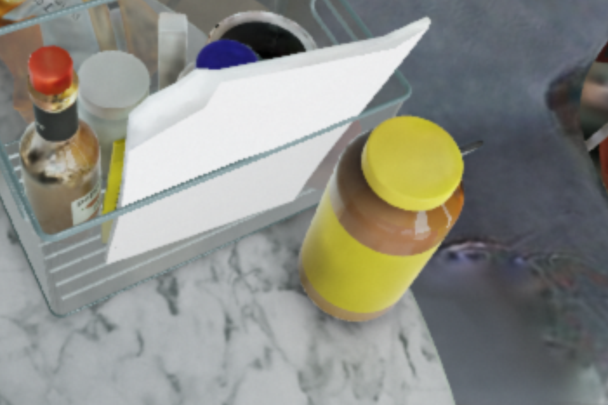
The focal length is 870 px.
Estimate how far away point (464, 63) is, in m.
1.069
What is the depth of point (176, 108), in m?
0.434
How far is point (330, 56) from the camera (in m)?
0.443
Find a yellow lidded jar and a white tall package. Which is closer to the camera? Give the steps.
Yellow lidded jar: pixel (350, 233), depth: about 50.8 cm
White tall package: pixel (223, 117), depth: about 44.0 cm
Compare the depths: 44.0 < 50.8
Closer: white tall package
